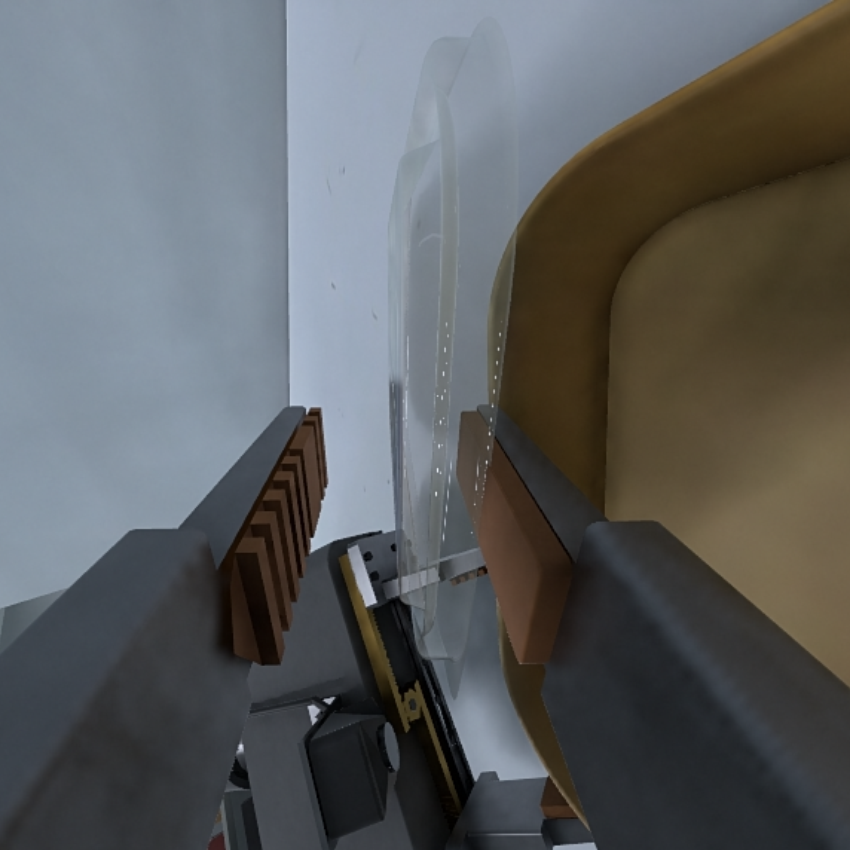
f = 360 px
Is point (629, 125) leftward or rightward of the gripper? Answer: Right
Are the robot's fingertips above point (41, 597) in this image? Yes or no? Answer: Yes
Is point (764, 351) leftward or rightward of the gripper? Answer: Right
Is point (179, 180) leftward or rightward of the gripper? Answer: Left
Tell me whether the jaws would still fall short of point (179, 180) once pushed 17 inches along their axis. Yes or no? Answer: No
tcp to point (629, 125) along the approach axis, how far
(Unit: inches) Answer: 0.4 inches
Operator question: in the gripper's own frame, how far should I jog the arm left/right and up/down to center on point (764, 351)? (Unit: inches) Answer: 3.0 inches right and 0.6 inches up
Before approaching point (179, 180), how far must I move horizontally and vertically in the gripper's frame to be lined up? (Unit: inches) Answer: 6.9 inches left and 3.8 inches up
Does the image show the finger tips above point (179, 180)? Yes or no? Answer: No
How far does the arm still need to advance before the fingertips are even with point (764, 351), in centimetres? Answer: 1.0 centimetres
